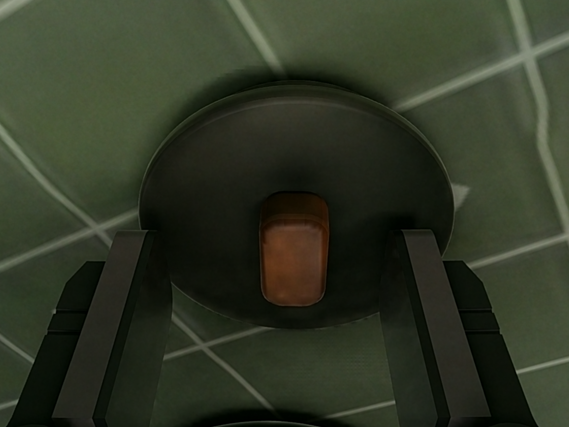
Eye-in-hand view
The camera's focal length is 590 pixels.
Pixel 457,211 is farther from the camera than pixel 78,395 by 0.051 m.
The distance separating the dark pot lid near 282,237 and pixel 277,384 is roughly 0.085 m.
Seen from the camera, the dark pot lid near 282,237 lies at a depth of 0.098 m.
